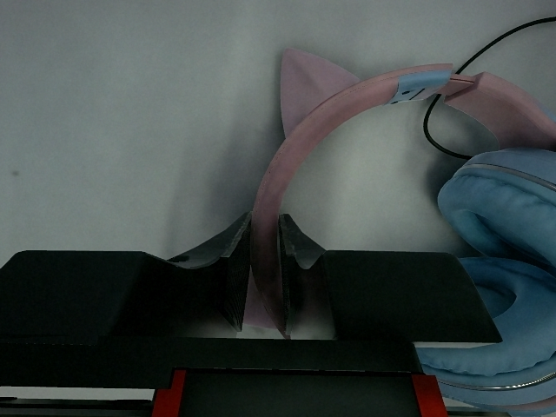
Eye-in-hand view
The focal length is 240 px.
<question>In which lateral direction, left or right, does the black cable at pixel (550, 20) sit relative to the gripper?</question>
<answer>Pretty sure it's right.</answer>
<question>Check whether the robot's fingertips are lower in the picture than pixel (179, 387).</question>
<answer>No.</answer>
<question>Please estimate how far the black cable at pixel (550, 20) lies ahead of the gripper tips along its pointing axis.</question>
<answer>About 9.4 centimetres.</answer>
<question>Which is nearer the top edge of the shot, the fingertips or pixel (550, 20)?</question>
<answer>Pixel (550, 20) is nearer the top of the shot than the fingertips.</answer>
